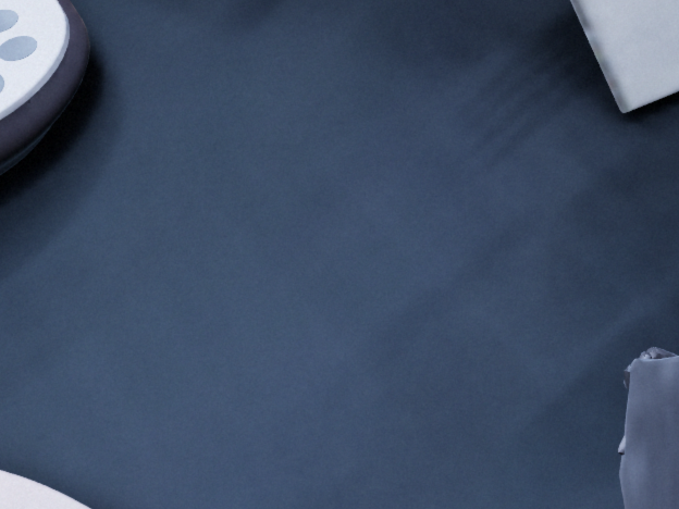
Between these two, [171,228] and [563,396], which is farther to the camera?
[171,228]

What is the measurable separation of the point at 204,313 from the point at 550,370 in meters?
0.081

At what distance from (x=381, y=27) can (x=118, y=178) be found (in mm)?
74

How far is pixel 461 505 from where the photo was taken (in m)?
0.244

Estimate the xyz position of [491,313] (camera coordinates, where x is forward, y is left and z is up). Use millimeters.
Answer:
(266, -30, -12)

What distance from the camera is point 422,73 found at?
31.1 cm

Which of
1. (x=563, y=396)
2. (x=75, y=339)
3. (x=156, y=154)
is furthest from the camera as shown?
(x=156, y=154)

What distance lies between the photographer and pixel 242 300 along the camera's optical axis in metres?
0.292

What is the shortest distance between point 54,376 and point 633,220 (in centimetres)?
13.2

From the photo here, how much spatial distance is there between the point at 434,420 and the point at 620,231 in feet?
0.173

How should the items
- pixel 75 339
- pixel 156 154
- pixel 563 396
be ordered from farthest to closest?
pixel 156 154, pixel 75 339, pixel 563 396

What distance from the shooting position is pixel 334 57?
32.5cm

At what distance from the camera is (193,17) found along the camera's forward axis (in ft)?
1.164

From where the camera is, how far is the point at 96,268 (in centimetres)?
31.5

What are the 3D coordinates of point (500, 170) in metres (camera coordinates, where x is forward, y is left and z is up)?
(0.285, -0.034, 0.018)

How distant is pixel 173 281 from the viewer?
0.303 meters

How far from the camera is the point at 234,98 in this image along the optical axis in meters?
0.331

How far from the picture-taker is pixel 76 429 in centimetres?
29.0

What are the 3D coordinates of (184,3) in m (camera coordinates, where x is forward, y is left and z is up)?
(0.360, 0.042, 0.067)

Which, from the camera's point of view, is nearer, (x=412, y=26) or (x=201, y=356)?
(x=201, y=356)

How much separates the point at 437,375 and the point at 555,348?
0.077ft

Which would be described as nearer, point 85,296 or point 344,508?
point 344,508

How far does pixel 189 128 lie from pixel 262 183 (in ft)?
0.103
